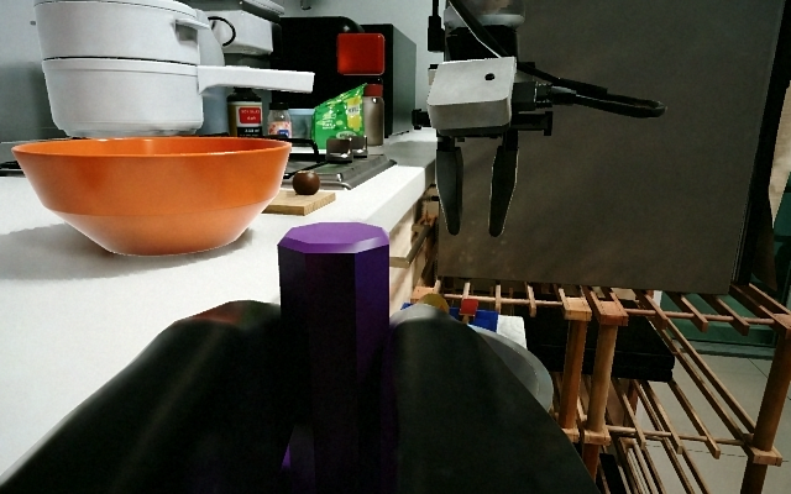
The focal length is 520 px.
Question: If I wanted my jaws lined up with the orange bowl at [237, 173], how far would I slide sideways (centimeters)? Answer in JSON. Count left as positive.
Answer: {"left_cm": 7.8}

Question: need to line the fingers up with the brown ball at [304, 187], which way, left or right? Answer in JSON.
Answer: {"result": "left"}

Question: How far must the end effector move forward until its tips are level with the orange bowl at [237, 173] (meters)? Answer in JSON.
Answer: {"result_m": 0.204}

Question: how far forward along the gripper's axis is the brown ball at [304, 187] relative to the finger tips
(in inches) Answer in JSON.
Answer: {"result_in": 14.8}

